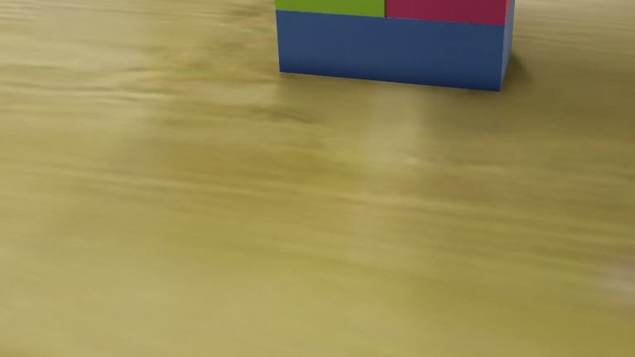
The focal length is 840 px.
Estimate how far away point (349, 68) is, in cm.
23.7
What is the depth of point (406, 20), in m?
0.23
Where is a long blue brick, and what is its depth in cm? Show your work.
Pixel: (356, 41)
Edge pixels: (278, 56), (512, 40)
Size in the image = sqrt((512 - 278)^2 + (56 - 40)^2) = 235 px
True size: about 6.6 cm
Depth = focal length * true size / size in the image = 840 * 6.6 / 235 = 23.6 cm
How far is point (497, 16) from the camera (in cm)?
21.8
